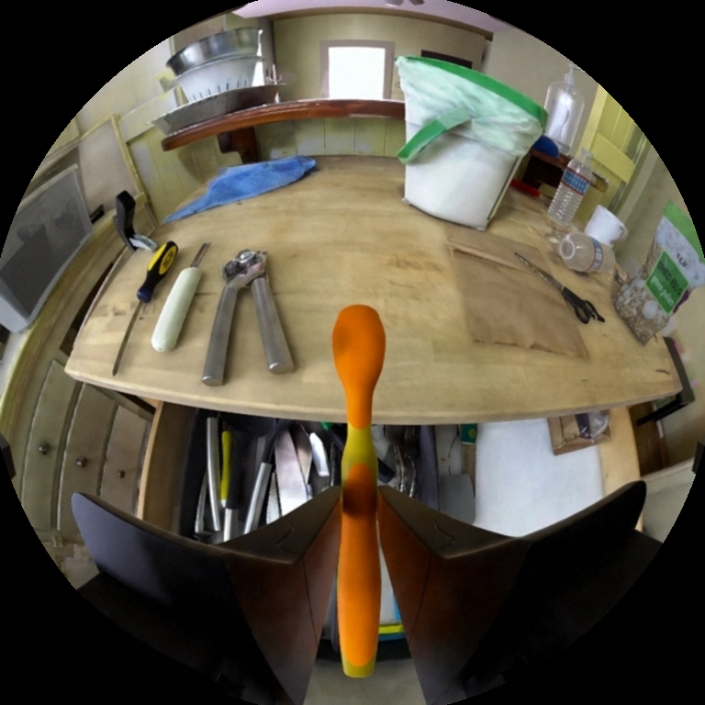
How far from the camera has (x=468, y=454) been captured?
12.94 inches

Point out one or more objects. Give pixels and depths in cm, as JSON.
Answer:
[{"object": "kitchen drawer", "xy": [69, 383], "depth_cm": 36.0}, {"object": "metal utensil", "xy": [214, 460], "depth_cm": 28.9}, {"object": "bin", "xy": [487, 143], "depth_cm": 19.0}, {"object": "blue cloth", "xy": [232, 183], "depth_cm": 37.1}]

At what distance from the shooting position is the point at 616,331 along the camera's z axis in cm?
22.3

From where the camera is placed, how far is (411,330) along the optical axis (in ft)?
0.696

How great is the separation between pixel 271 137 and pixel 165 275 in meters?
0.548

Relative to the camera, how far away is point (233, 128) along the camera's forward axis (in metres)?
0.337

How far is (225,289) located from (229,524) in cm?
28.5

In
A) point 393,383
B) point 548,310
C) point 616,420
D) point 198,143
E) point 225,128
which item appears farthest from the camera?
point 198,143

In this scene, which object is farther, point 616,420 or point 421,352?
point 616,420

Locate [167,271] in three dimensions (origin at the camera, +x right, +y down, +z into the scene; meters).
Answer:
(-0.242, -0.106, 0.255)

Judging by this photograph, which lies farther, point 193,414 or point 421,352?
point 193,414

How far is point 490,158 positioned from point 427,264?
0.561ft

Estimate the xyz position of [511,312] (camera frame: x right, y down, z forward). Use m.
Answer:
(0.167, -0.042, 0.225)

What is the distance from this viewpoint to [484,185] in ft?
0.807

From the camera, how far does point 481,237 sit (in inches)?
11.84

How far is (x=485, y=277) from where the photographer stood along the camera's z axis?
9.89 inches

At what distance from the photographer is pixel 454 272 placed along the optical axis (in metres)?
0.257

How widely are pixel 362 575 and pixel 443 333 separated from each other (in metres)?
0.191
